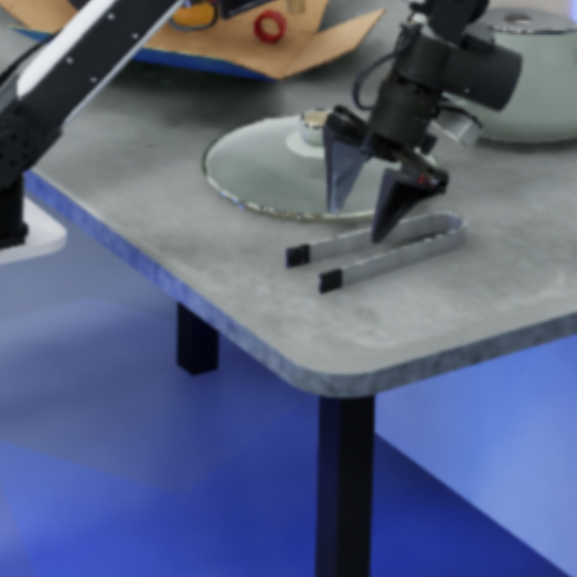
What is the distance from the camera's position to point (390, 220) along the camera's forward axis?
446.6 centimetres

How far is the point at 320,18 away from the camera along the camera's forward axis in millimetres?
5007

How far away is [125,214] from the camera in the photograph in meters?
4.604

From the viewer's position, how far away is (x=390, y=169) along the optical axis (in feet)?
14.544

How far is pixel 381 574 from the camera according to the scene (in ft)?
17.955

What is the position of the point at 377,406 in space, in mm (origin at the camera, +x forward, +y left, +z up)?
(5757, -109, -144)

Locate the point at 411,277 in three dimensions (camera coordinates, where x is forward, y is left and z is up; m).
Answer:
(4.494, -0.118, 0.010)

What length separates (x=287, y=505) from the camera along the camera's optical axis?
5612 mm

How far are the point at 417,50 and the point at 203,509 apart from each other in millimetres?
1281

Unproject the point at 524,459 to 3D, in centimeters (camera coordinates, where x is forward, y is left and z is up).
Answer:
(550.1, -27.6, -20.0)

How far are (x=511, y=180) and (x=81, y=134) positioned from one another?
1.451 ft

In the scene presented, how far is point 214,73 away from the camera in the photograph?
4907 millimetres

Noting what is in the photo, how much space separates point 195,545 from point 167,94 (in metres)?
0.834

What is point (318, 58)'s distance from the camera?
16.044 feet

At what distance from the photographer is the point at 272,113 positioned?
4821 mm
